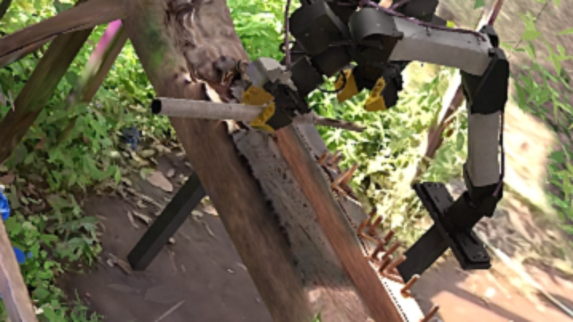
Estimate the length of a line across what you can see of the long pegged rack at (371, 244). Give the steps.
Real size ≈ 10.7 cm
Edges: (343, 261), (395, 231)
Apparent size = √((395 - 343)² + (261 - 231)²) = 60 px
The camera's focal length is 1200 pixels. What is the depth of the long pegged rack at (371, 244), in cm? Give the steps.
Distance = focal length × real size / apparent size = 1200 × 10.7 / 60 = 214.0 cm
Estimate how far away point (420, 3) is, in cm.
230.6
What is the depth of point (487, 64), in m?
2.02
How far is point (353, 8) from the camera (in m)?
2.55
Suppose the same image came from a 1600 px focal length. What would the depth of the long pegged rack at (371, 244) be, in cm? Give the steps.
Distance = focal length × real size / apparent size = 1600 × 10.7 / 60 = 285.3 cm
